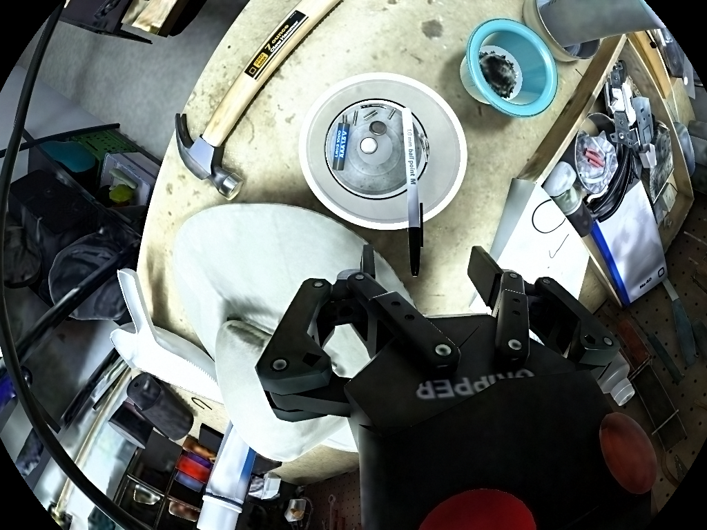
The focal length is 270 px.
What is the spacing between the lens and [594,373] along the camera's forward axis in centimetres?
7.3

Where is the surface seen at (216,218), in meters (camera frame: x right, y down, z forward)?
(-0.120, -0.041, 0.214)

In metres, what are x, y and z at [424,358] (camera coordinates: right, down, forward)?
(0.021, 0.027, 0.074)

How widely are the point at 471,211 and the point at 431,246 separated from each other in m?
0.056

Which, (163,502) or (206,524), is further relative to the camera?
(163,502)

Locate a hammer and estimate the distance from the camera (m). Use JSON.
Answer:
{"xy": [269, 55], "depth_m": 0.176}

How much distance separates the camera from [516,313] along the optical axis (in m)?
0.088

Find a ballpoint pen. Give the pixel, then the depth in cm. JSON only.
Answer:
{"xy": [417, 236], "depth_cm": 19.0}

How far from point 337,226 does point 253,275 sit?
97 millimetres

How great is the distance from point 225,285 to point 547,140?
371 mm

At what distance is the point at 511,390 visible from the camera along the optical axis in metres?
0.040

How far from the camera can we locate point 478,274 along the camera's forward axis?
15.0 centimetres

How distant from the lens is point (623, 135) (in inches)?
5.89

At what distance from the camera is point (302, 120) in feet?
0.731

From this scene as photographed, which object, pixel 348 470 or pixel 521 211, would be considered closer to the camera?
pixel 521 211

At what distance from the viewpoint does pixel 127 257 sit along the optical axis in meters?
0.572

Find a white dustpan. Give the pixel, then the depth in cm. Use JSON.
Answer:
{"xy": [161, 352], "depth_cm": 39.0}

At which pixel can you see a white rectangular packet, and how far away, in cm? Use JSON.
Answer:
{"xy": [642, 263], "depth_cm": 21.3}

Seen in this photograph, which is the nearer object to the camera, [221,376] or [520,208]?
[520,208]

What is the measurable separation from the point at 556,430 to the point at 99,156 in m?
1.434

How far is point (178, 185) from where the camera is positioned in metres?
0.253

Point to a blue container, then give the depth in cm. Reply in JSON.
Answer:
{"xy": [500, 34], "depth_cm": 13.3}
